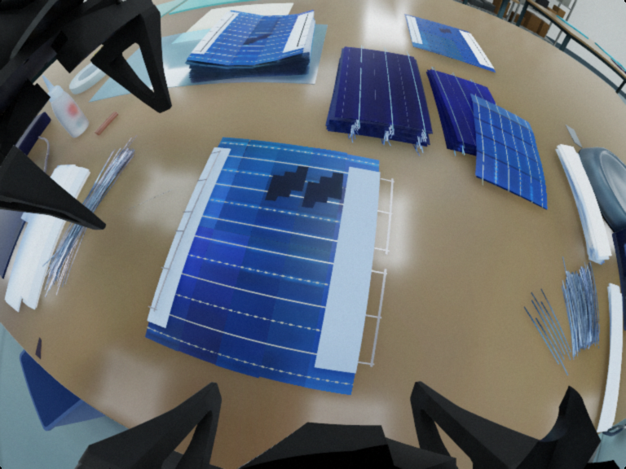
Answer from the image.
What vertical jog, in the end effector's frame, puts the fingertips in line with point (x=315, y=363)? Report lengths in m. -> The gripper's vertical error to point (x=315, y=363), expressed in its own frame, is 0.030 metres down.
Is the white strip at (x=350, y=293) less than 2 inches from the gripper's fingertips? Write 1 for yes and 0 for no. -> 0
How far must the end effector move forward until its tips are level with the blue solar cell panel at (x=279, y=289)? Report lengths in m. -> Close to 0.095 metres.
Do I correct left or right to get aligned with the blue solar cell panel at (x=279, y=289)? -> Left for the blue solar cell panel at (x=279, y=289).
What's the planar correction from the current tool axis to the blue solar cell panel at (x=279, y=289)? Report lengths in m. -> It's 0.027 metres to the left and 0.014 metres up.
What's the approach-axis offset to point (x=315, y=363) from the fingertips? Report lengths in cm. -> About 5.9 centimetres.
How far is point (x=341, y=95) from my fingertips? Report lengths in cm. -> Around 29.2 centimetres, I'd say.
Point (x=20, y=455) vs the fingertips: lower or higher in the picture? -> Point (x=20, y=455) is lower in the picture.
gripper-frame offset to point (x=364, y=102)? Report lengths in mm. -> Using the gripper's own axes, the move from the fingertips to point (x=364, y=102) is 57 millimetres to the right, 181 millimetres up and 212 millimetres forward.
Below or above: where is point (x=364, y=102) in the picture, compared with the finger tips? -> In the picture, point (x=364, y=102) is above the finger tips.
